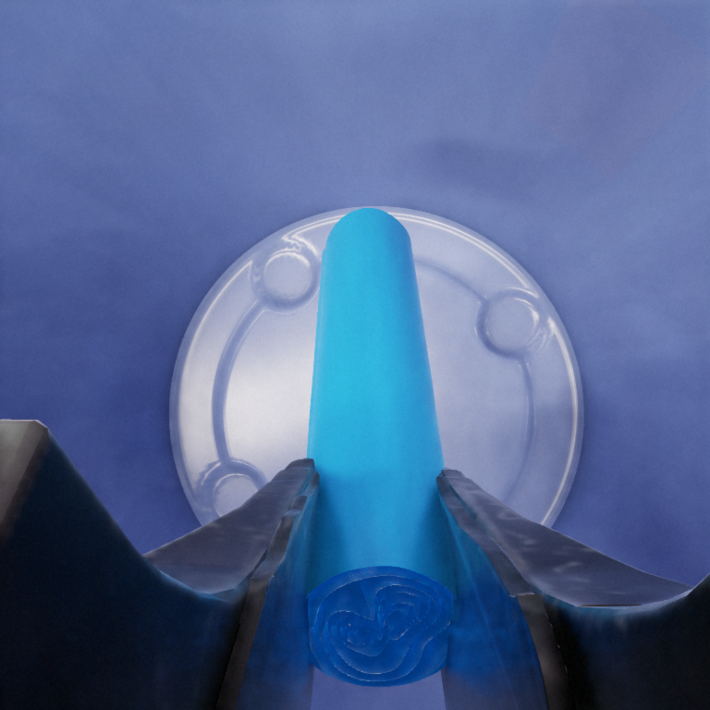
Input: Give me the direct distance from pixel <705, 320> to pixel <463, 495>. Use millimetres.
Output: 148 millimetres
Input: Which one is farther, camera-wise: pixel <705, 320> or pixel <6, 630>?
Output: Pixel <705, 320>
Input: Let me know whether pixel <463, 495> is farther from the camera than 270 millimetres. Return a boolean.
Output: False
Input: Which one's further back, pixel <291, 391> or pixel <492, 672>?
Output: Pixel <291, 391>
Input: Out of pixel <553, 122> and pixel <349, 696>, which one is the farther away?
Output: Pixel <349, 696>
Input: How far off is pixel <349, 696> from pixel <291, 391>, in millimetres?
Output: 129 millimetres
